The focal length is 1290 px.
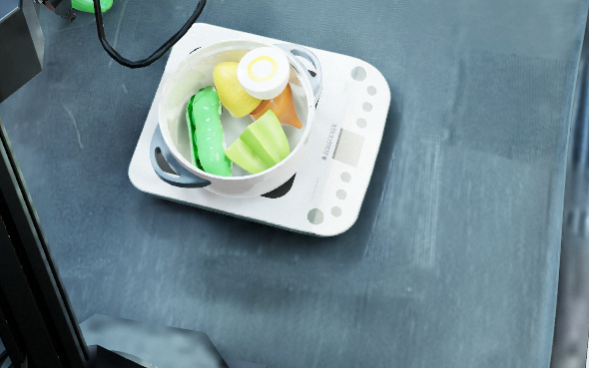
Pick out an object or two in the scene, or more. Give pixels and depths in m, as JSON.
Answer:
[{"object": "long green vegetable", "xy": [211, 108], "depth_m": 0.983}]

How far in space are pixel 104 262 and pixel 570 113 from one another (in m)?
0.390

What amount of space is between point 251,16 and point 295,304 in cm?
25.7

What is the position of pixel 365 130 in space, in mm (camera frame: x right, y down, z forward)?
(56, -42, 1009)

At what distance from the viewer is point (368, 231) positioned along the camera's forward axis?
1007 millimetres

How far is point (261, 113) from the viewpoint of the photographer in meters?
0.981

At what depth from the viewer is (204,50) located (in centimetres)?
97.5

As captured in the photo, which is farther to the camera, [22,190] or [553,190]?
[553,190]

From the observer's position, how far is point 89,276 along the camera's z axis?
1007 mm

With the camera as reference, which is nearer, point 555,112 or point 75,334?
point 75,334

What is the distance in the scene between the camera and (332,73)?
3.354ft

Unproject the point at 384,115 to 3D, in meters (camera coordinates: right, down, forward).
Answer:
(0.071, -0.054, 1.017)

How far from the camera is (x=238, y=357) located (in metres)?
0.975

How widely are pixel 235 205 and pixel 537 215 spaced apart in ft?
0.774

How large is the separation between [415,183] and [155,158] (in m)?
0.211

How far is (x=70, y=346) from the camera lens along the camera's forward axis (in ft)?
2.424

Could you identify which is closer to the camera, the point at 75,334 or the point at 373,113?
the point at 75,334

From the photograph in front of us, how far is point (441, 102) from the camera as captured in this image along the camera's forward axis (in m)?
1.045
